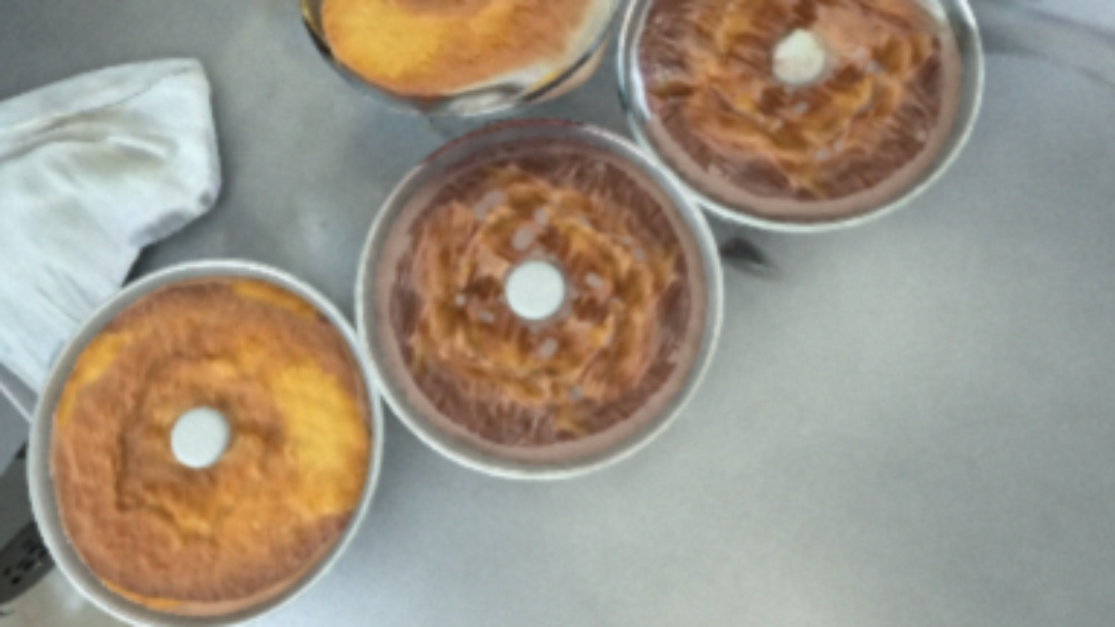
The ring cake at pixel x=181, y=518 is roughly 17.9 cm across.
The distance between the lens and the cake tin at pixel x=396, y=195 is 47.5 cm.
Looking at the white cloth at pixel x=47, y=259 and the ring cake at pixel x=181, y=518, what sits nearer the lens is the ring cake.
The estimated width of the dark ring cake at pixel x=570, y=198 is 18.0 cm.
